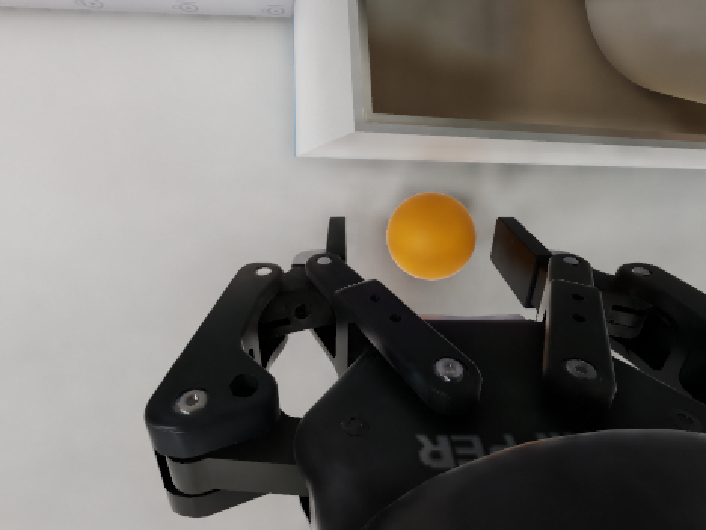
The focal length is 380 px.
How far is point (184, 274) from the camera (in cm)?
17.2
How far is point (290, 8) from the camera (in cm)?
16.2
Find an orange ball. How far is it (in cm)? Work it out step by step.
Location: (426, 249)
Endpoints: (400, 267), (462, 205)
Size in the image = √((462 - 400)² + (267 - 205)²) = 88 px
Real size ≈ 3.7 cm
Distance = focal length · real size / size in the image = 380 · 3.7 / 88 = 16.0 cm
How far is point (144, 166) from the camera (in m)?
0.165
